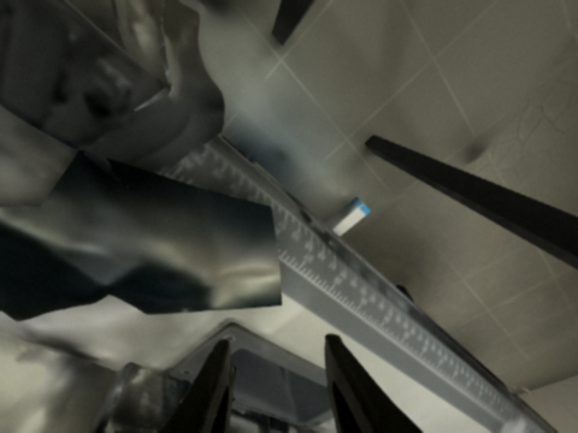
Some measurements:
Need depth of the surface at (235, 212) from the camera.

about 3.7 in

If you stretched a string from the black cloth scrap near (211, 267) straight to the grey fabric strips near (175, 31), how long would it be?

about 6.3 in

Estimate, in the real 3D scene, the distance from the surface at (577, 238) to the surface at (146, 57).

about 19.9 in

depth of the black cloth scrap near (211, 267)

about 4.0 in

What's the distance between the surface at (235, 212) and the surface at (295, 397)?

about 7.7 in

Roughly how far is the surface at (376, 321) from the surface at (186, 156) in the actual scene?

about 5.8 in

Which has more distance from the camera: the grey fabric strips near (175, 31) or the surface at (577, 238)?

the surface at (577, 238)

